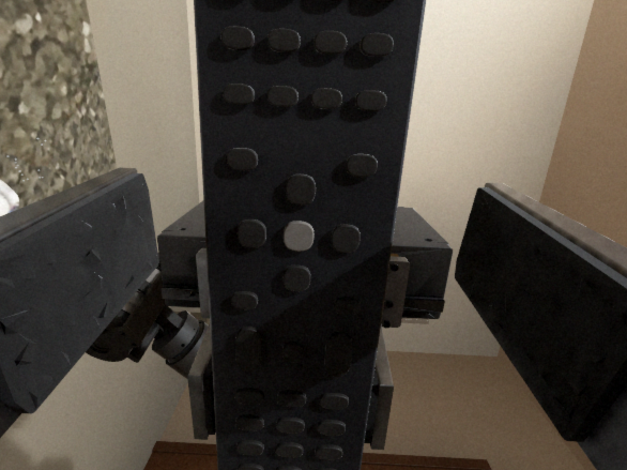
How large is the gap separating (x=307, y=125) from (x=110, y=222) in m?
0.043

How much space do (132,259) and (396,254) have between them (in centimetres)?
13.4

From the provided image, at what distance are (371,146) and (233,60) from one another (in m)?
0.033

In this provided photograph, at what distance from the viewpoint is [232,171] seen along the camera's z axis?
0.075 meters

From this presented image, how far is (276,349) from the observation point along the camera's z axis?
0.090 metres

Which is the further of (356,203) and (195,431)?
(195,431)

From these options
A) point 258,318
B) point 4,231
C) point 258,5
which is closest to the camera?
point 4,231

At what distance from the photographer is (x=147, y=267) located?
78 millimetres

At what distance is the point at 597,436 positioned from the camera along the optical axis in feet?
0.148

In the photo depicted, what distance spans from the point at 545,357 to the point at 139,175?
84mm

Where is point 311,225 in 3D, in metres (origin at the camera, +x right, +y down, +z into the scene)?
(0.000, -0.002, 0.079)

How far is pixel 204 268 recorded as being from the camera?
0.548 feet

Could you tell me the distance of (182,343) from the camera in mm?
441

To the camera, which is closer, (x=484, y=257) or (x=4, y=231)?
(x=4, y=231)

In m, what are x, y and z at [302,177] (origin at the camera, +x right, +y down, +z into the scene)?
(-0.003, -0.013, 0.074)

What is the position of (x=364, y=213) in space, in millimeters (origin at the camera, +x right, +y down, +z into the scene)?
(12, -5, 78)

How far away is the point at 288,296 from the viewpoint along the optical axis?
8.5cm

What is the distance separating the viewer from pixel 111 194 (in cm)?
6.4

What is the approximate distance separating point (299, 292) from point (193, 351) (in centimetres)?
41.9

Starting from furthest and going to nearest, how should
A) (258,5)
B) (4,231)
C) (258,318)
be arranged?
(258,318), (258,5), (4,231)

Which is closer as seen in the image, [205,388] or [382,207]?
[382,207]

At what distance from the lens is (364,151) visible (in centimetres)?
7.3
